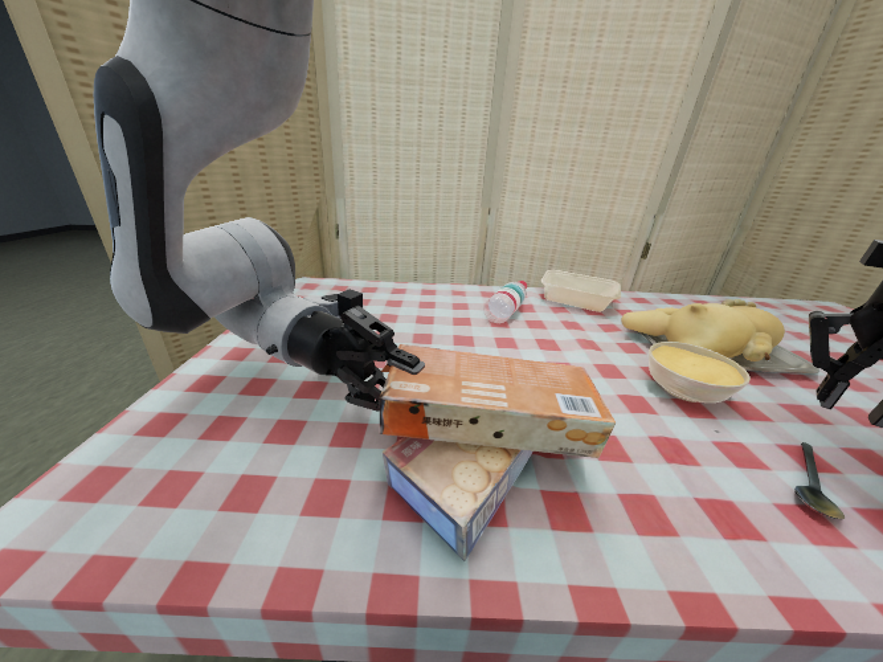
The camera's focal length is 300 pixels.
- Is the clear plastic bottle or the dark spoon the nearer one?
- The dark spoon
- Jaw opening for the orange food box @ (497, 417)? I need it in centimeters. Roughly is fine. Write numbers in words.
- Ten centimetres
- Please, the length of the orange food box @ (497, 417)? I need it in centimeters. Roughly is fine. Write numbers in words.
- Twenty-two centimetres
